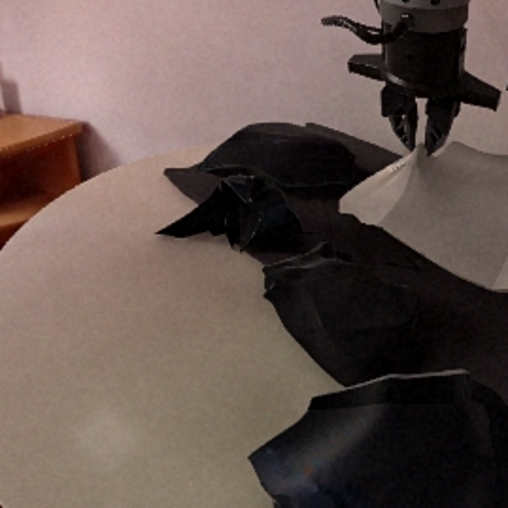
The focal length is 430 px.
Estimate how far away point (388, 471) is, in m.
0.189
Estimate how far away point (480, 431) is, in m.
0.197
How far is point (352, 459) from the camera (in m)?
0.197
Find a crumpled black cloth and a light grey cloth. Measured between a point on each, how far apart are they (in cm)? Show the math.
Crumpled black cloth: at (267, 220), depth ≈ 46.5 cm
Light grey cloth: at (459, 218), depth ≈ 42.2 cm
Gap across the image ≈ 19.9 cm
Depth gap = 46.5 - 42.2 = 4.3 cm
Straight-line distance = sqrt(gap across the image^2 + depth gap^2) = sqrt(19.9^2 + 4.3^2) = 20.4 cm
